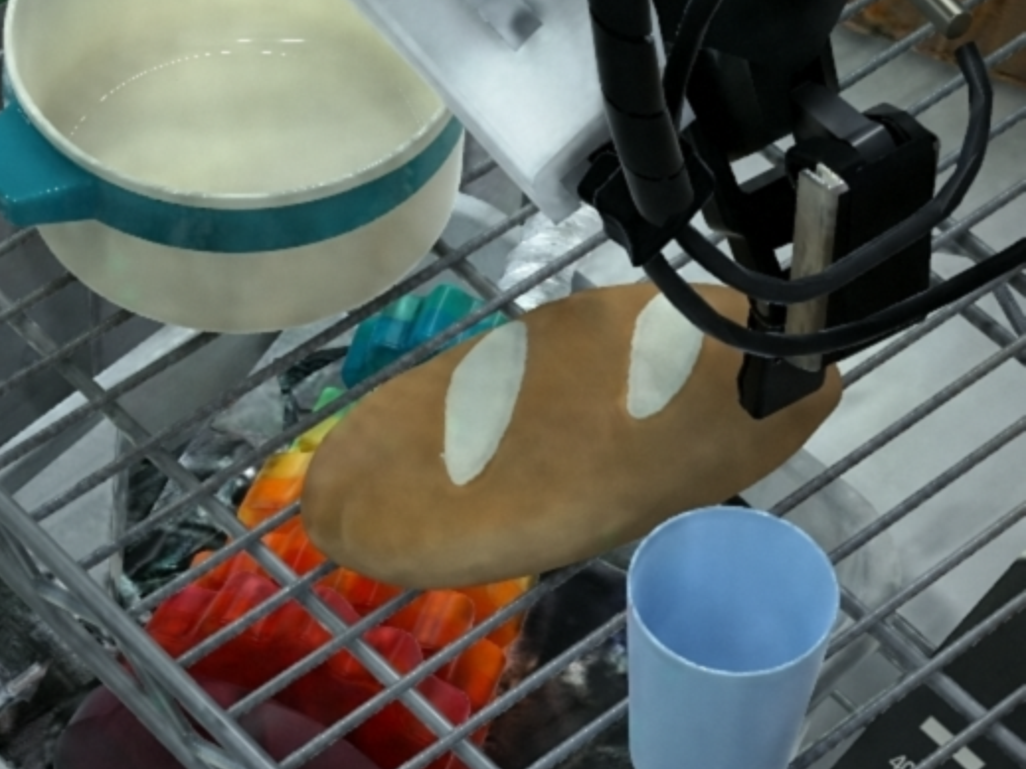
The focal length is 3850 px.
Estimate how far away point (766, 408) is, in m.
0.913
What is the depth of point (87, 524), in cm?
154.7
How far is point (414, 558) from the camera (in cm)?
93.5
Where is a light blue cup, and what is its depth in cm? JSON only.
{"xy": [734, 592], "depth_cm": 91.7}
